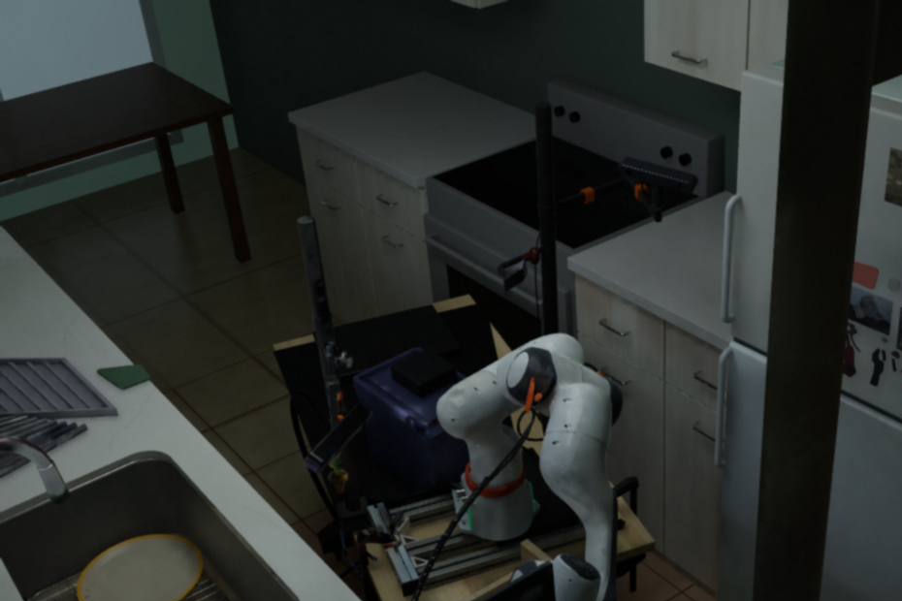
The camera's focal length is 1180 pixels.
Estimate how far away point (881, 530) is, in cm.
241.0
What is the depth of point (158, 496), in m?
2.727
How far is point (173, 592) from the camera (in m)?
2.565
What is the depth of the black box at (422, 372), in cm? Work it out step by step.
True size ~ 12.1 cm
Edge pixels: (400, 384), (446, 361)
Size in the image = sqrt((446 - 400)**2 + (384 - 361)**2) = 51 px
Depth = focal length * true size / size in the image = 1180 * 12.1 / 51 = 280.0 cm
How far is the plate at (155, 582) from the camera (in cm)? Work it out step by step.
True size ~ 27.2 cm
Edge pixels: (77, 598), (201, 556)
Size in the image = sqrt((201 - 77)**2 + (598 - 556)**2) = 131 px
Depth = focal length * true size / size in the image = 1180 * 27.2 / 131 = 245.0 cm
